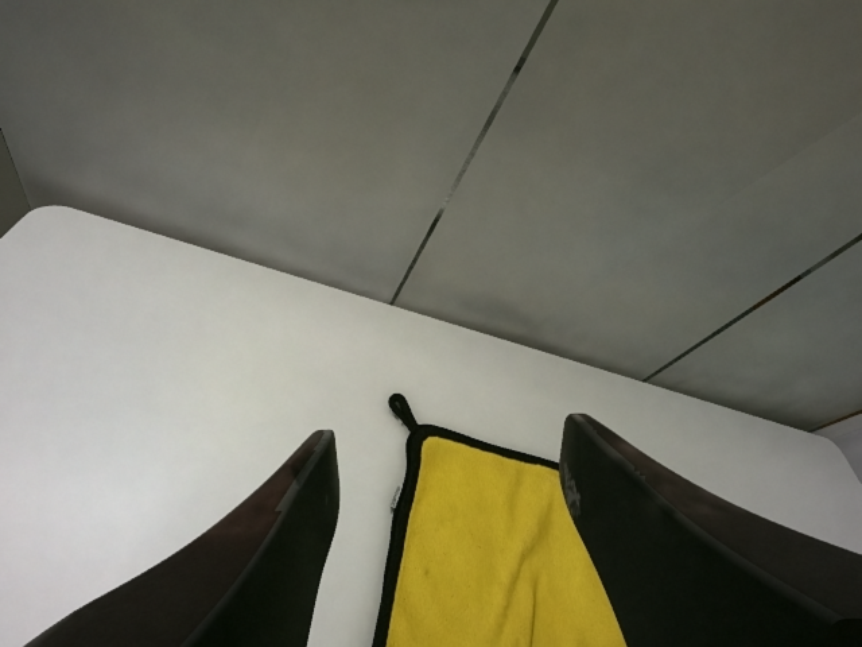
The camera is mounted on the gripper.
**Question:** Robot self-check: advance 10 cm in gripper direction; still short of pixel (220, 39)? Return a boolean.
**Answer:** True

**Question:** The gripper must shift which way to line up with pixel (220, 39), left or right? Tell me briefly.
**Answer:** Pretty sure it's left.

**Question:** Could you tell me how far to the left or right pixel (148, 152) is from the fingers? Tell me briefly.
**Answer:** Probably 26.0 cm to the left.

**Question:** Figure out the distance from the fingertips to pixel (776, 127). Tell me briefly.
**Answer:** 42.5 cm in a straight line.

